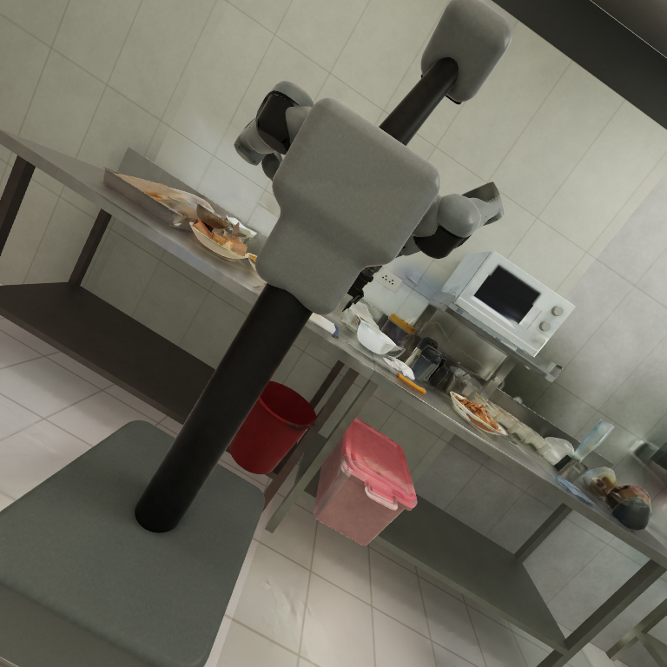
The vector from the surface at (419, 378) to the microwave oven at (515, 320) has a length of 0.46 meters.
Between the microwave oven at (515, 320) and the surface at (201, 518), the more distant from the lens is the microwave oven at (515, 320).
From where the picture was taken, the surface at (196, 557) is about 0.88 meters away.
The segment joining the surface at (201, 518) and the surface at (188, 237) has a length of 1.01 meters.
